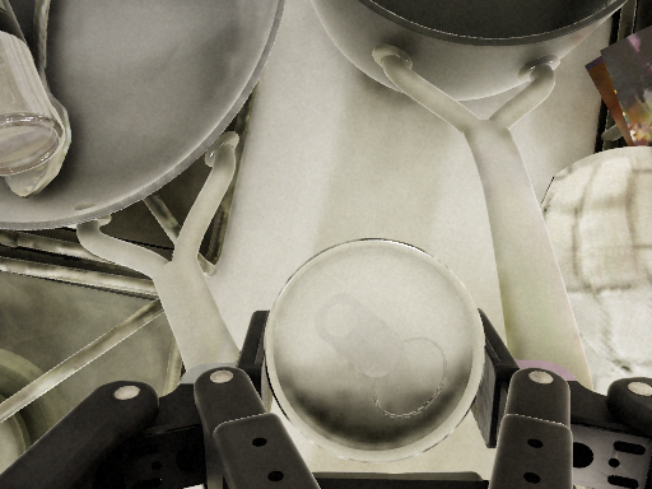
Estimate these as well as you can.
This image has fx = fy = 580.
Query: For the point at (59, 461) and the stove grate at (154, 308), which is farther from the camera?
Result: The stove grate at (154, 308)
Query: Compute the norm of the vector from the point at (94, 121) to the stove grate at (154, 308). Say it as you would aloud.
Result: Ninety millimetres
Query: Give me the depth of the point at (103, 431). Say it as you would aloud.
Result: One hundred five millimetres
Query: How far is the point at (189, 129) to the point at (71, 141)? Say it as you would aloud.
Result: Fifty-four millimetres
